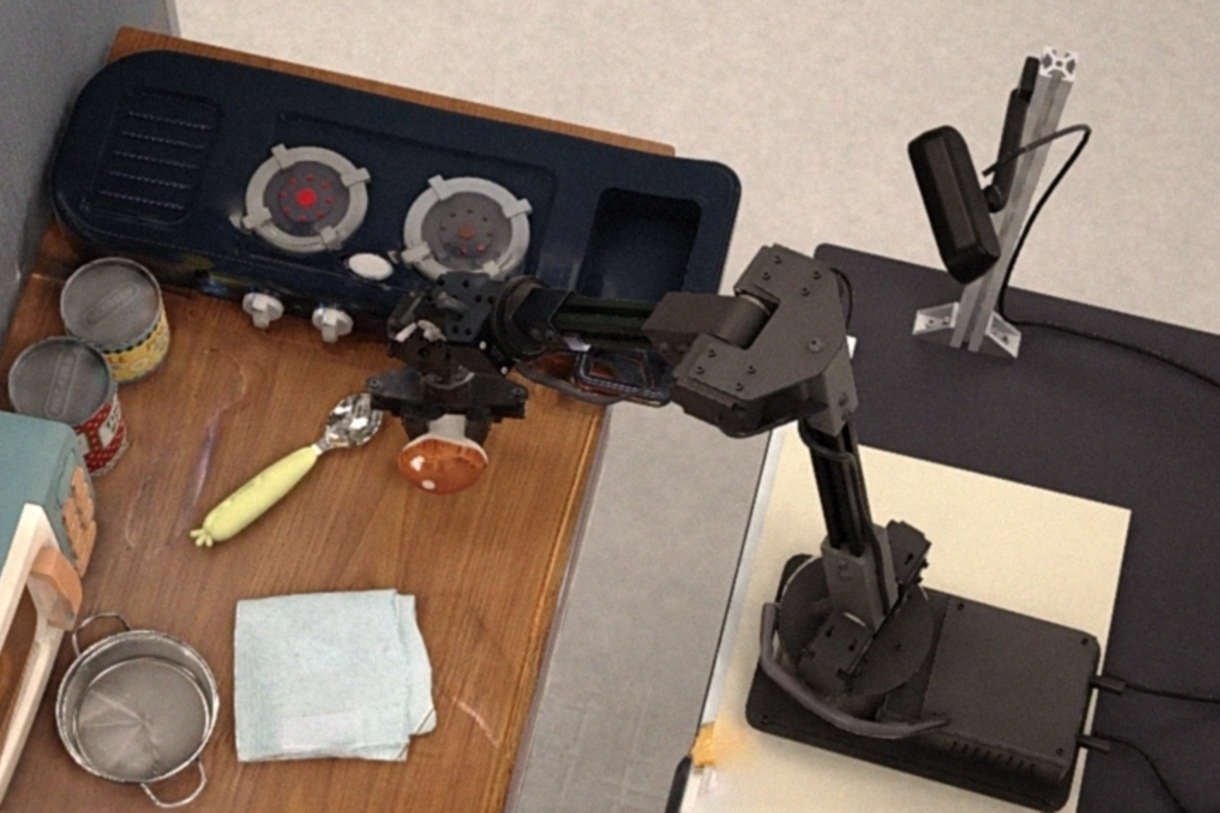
the silver metal pot width, estimated	0.10 m
object width the light blue napkin	0.12 m
the silver metal pot distance from viewpoint	1.80 m
